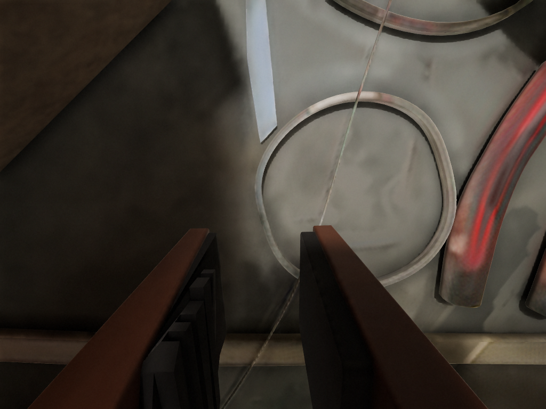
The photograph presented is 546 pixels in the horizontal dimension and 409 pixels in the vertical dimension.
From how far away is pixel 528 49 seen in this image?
0.123 metres

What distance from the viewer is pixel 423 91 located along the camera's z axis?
12.5 centimetres

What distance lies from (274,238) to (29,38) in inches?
4.32

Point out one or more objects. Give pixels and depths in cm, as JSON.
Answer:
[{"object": "red handled pliers", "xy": [505, 167], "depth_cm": 11.4}, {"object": "thin ring", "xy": [446, 165], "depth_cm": 12.2}]

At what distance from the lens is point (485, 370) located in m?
0.143

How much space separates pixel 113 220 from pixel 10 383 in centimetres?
10.1

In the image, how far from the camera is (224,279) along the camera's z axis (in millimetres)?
134

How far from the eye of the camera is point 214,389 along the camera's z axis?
1.78 inches

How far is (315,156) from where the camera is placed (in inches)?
5.02

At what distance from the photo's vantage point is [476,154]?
129mm

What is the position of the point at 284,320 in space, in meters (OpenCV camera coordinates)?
(0.006, 0.058, 0.137)

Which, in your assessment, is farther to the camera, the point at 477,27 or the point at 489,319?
the point at 489,319

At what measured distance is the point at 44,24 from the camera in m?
0.080

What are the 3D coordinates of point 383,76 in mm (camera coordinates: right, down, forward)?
(50, -57, 124)

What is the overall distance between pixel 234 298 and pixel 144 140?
0.282 ft

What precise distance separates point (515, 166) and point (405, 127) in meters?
0.046
